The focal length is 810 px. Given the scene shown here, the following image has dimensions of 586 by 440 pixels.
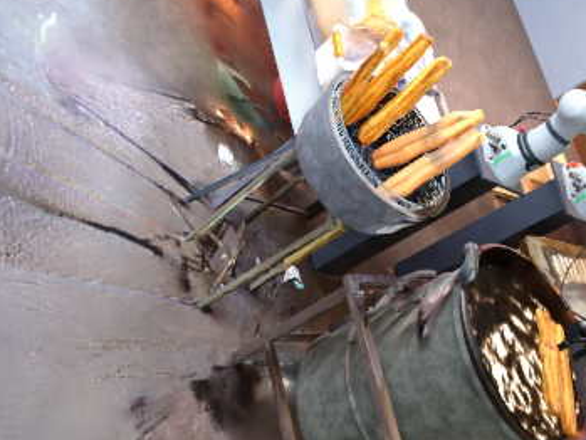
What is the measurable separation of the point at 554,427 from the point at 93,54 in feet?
6.329

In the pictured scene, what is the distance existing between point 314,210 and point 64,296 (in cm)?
112.5

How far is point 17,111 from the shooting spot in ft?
8.242

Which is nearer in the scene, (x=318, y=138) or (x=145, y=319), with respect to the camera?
(x=318, y=138)

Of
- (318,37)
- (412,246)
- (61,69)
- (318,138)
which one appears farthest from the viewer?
(412,246)

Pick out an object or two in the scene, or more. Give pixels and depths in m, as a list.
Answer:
- fried dough stick (549, 346): 2.294 m
- metal stand (306, 249): 2.617 m

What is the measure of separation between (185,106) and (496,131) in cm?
115.4

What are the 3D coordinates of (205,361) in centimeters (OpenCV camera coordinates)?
(-27.7, 45.0, 256.5)

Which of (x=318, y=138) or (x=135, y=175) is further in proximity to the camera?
(x=135, y=175)

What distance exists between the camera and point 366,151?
247.4 centimetres

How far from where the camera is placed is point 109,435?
223.3 centimetres

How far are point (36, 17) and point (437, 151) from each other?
4.661 ft

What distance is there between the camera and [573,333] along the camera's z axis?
2.151 metres

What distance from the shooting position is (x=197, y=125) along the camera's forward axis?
3.032 meters

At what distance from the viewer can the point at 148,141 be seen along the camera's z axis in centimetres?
282.6

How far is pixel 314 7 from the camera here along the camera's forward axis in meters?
2.542

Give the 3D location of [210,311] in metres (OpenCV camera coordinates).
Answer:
(-0.271, 0.302, 2.672)

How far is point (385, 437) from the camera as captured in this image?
2.091 meters
